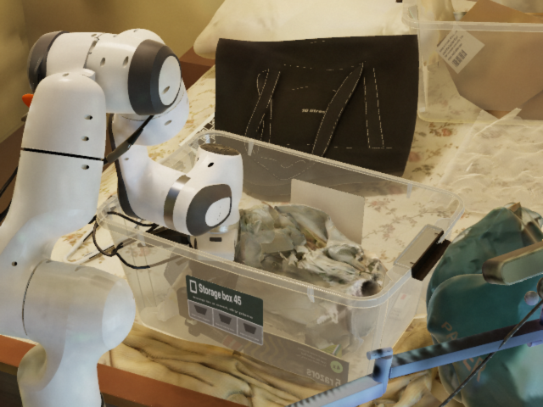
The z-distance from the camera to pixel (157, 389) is 1.91 m.
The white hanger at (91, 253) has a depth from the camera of 2.43 m.
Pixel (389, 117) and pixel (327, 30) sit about 0.36 m from each other.
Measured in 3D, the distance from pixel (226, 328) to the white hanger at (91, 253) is 0.49 m.
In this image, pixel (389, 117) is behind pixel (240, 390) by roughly 0.62 m.
